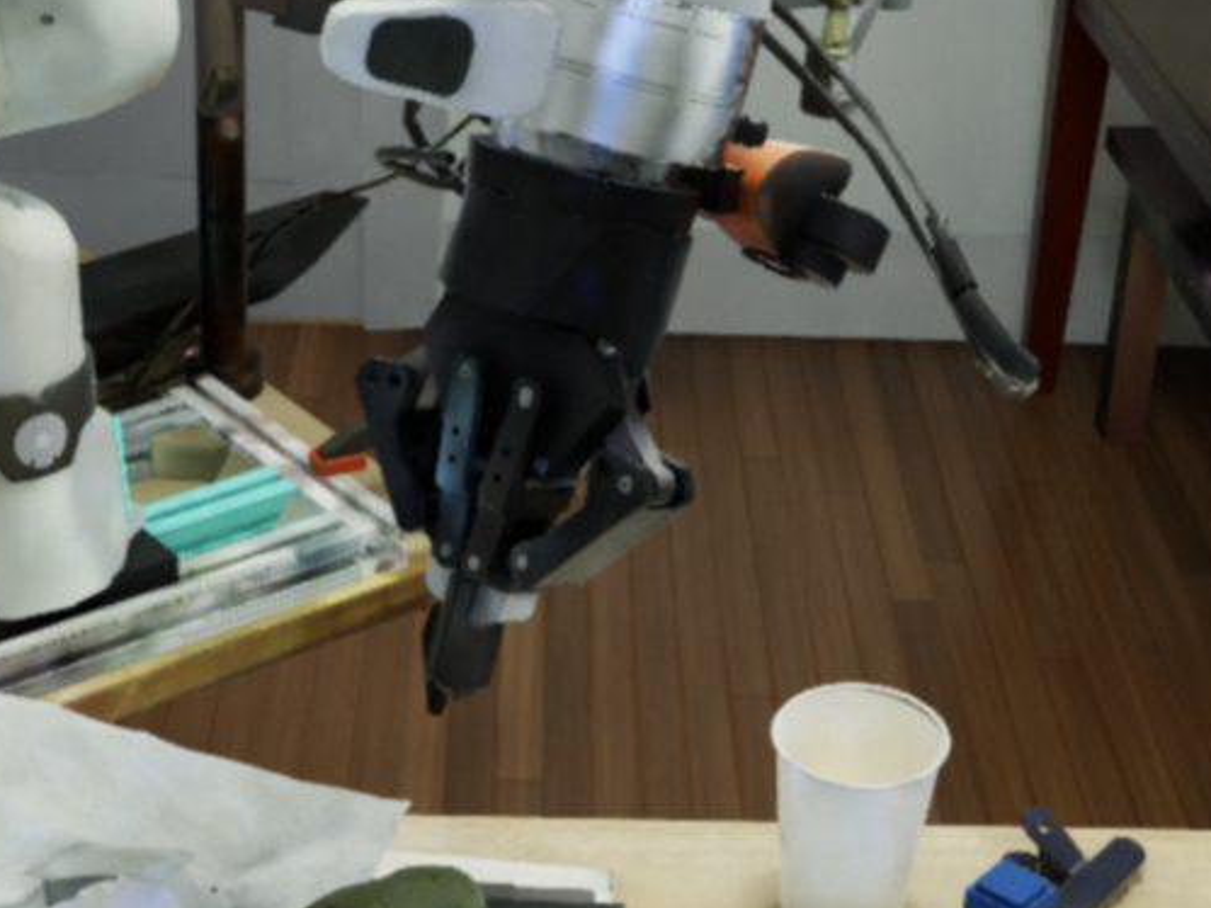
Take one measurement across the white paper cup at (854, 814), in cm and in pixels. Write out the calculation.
Real span ≈ 6.9 cm
Opposite edges: (779, 806), (924, 822)
Apparent span = sqrt((924 - 779)^2 + (822 - 806)^2) = 146 px
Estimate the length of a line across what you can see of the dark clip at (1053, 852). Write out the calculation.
Real span ≈ 5.7 cm
Opposite edges: (1021, 822), (1106, 902)
Apparent span = sqrt((1106 - 1021)^2 + (902 - 822)^2) = 117 px
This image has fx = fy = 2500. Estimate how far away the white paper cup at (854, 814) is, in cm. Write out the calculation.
Depth = focal length * real span / apparent span = 2500 * 6.9 / 146 = 118.2 cm
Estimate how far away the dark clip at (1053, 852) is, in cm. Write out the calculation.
Depth = focal length * real span / apparent span = 2500 * 5.7 / 117 = 121.8 cm
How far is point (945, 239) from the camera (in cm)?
80.7
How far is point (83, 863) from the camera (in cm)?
85.2
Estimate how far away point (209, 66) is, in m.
1.718
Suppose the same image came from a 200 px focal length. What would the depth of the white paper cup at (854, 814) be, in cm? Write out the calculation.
Depth = focal length * real span / apparent span = 200 * 6.9 / 146 = 9.5 cm
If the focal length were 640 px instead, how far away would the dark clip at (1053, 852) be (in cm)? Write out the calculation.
Depth = focal length * real span / apparent span = 640 * 5.7 / 117 = 31.2 cm
